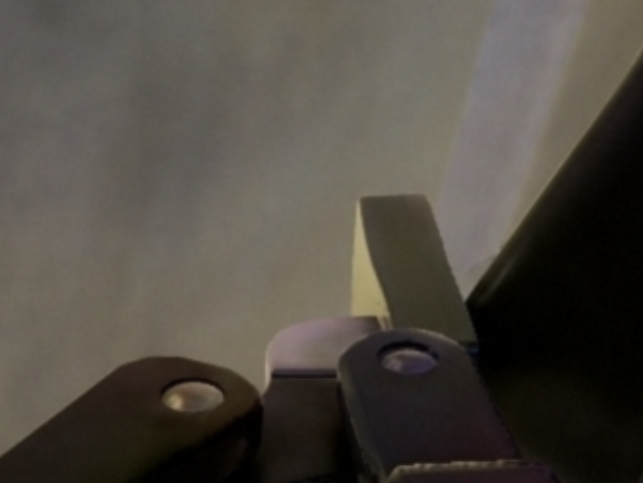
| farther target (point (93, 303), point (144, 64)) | point (93, 303) |
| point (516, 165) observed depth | 13 inches |
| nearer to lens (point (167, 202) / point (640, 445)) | point (640, 445) |
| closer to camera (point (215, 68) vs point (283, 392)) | point (283, 392) |
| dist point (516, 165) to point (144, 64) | 8 inches |
